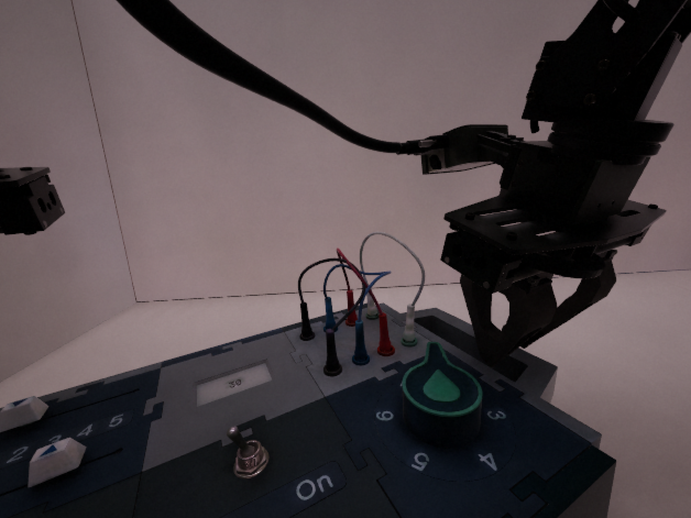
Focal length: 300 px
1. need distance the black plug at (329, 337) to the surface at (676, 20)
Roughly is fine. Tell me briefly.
About 24 cm.
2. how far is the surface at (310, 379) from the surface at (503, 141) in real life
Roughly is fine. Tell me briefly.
Approximately 20 cm.
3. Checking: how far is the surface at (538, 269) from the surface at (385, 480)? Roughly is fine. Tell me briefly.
My estimate is 13 cm.
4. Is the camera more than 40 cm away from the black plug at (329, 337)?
No
